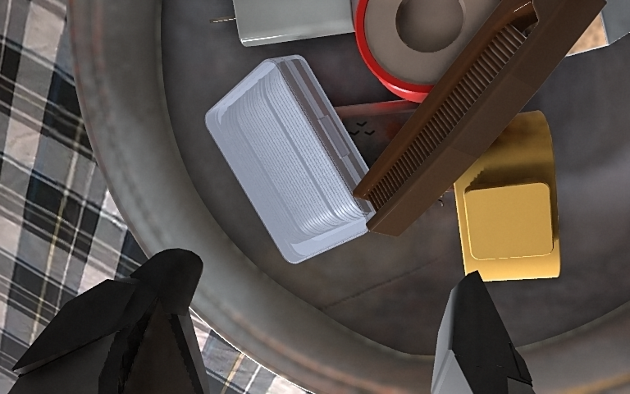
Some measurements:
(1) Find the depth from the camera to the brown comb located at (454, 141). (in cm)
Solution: Approx. 13.7 cm
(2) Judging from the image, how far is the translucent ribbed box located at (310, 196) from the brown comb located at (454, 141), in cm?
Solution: Approx. 7.0 cm
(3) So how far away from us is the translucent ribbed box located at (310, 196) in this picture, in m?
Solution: Approx. 0.189 m
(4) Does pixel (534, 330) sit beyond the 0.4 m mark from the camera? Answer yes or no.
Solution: No
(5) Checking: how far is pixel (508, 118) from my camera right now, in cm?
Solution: Approx. 13.7 cm
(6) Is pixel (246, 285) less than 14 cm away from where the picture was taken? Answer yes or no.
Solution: No
